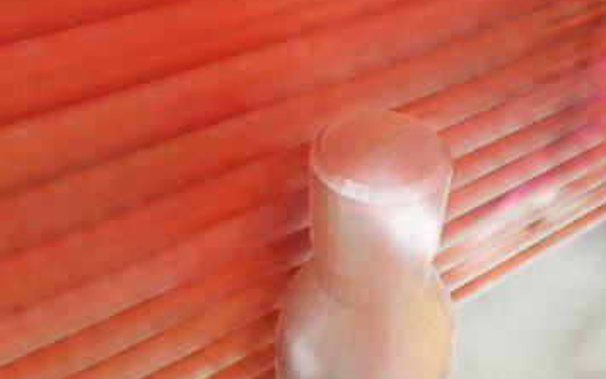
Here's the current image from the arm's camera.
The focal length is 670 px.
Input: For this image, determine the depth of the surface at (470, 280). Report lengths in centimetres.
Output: 18.8
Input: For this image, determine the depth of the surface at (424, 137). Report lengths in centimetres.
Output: 9.4
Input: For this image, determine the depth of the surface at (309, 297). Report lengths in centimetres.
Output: 10.8
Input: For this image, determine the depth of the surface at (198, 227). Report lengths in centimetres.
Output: 11.5
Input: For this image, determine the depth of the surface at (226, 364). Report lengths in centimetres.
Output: 14.4
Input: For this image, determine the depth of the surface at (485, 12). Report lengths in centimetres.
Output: 12.1
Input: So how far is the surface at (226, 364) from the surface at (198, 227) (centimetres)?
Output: 4.2
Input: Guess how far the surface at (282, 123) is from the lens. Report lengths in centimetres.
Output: 10.9
